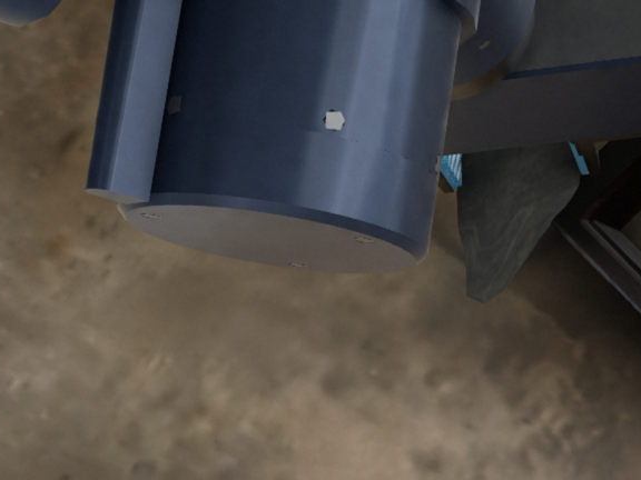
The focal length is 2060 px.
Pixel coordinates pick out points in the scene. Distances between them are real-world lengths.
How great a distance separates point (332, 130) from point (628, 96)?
0.218m

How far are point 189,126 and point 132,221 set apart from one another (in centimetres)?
3.5

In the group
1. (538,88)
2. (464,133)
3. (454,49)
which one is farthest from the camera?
(464,133)

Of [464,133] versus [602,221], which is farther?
[602,221]

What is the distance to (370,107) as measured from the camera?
16.02 inches

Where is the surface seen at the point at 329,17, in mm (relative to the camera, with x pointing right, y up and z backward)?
(2, 44, -406)

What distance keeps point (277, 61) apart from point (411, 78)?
0.028 meters

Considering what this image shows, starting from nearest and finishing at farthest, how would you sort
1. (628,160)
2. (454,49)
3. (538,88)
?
1. (454,49)
2. (538,88)
3. (628,160)

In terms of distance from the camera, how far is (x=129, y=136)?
407 mm

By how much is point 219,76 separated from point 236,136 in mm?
13

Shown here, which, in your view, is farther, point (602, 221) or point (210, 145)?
point (602, 221)

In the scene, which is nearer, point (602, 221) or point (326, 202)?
point (326, 202)

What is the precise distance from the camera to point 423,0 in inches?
16.41

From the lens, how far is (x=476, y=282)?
2.416 ft

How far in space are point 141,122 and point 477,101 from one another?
0.676ft

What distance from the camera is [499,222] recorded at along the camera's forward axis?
0.739 m

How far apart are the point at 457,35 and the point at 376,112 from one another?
0.035 m

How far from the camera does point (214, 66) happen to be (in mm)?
408

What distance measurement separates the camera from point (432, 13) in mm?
419

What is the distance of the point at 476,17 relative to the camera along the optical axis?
0.436 meters

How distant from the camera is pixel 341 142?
40.3cm

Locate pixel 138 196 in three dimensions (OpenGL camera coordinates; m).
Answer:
(-0.036, 0.009, -0.408)

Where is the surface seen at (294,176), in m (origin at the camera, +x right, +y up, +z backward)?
(-0.005, 0.012, -0.400)
